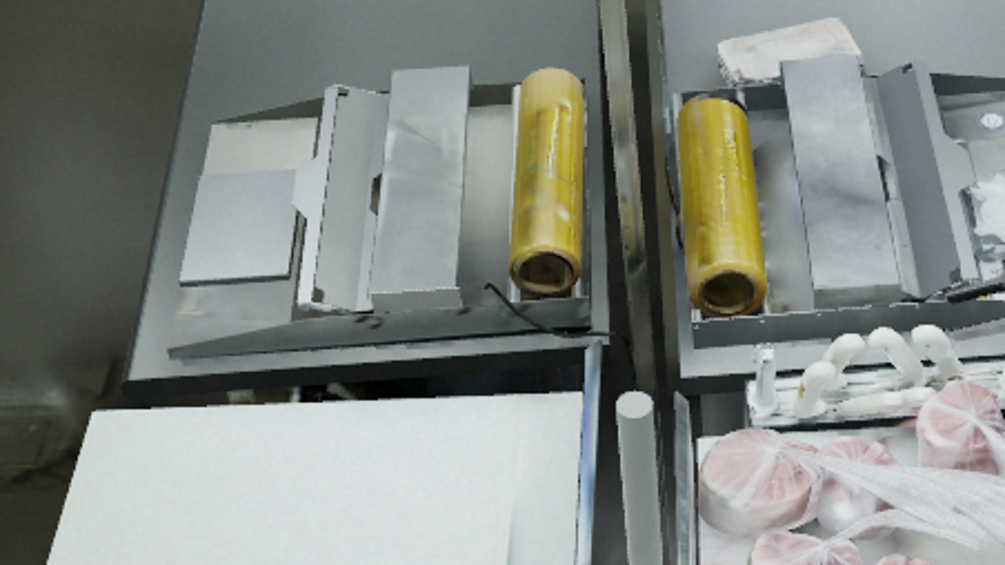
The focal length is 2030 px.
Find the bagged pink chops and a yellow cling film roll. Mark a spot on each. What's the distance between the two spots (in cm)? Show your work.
Bagged pink chops: pixel (752, 490), depth ~ 245.0 cm
Yellow cling film roll: pixel (737, 274), depth ~ 265.5 cm
Gap across the image ~ 25.2 cm
Depth gap = 265.5 - 245.0 = 20.5 cm
Total distance = sqrt(gap across the image**2 + depth gap**2) = sqrt(25.2**2 + 20.5**2) = 32.5 cm
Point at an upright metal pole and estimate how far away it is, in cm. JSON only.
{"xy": [643, 537], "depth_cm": 167.9}
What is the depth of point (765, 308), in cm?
268.5
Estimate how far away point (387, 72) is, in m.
3.19
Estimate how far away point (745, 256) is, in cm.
266.2
